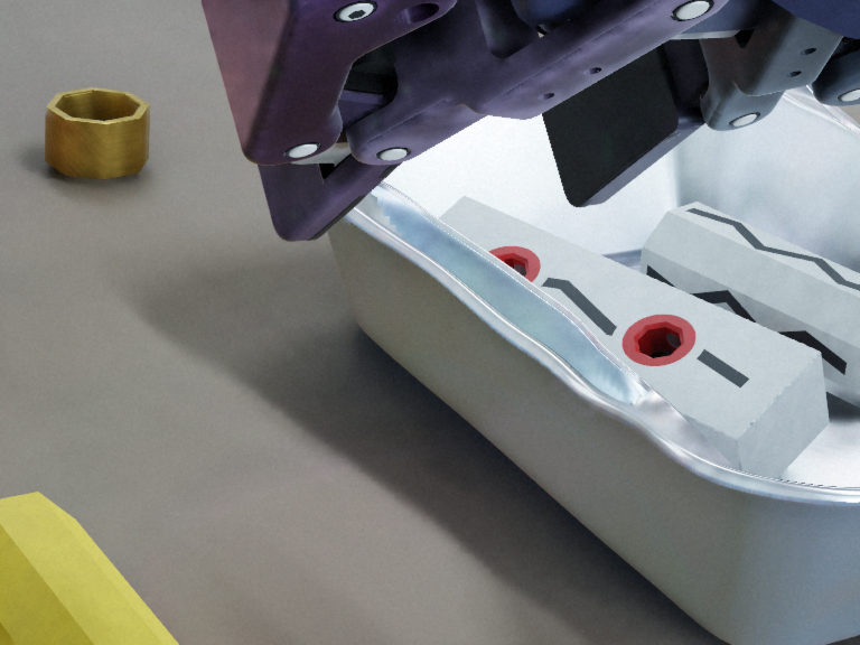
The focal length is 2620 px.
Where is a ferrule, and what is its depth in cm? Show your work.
Position in the image: (119, 132)
Edges: (44, 133), (148, 133)
Apparent span = 148 - 44 = 104 px
Real span ≈ 2.8 cm
Distance from the camera = focal length · real span / apparent span = 2620 · 2.8 / 104 = 70.5 cm
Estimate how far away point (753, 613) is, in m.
0.496
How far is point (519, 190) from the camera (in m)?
0.654
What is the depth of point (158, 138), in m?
0.731
